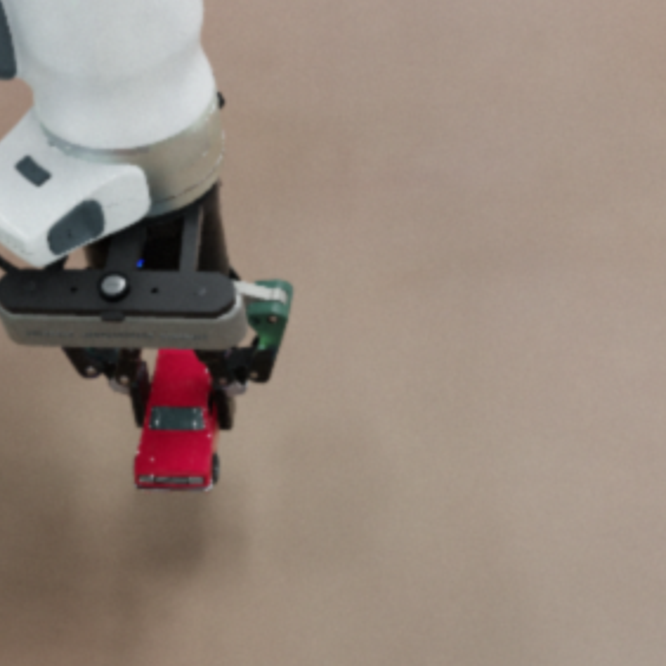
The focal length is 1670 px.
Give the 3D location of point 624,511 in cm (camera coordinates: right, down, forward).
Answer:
(17.7, 10.8, 100.5)

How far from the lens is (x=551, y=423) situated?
1.061 meters

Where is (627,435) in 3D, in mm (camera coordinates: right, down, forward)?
(186, 65, 1049)

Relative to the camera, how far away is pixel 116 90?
0.787m

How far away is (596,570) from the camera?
0.974 metres

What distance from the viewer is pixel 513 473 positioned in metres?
1.034

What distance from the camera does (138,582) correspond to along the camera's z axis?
99.5cm

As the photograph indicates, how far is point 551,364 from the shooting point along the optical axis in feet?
3.604

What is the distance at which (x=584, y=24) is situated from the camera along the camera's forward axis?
1.372 meters

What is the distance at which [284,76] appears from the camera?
1.349 metres

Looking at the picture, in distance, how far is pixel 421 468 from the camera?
1.042 m
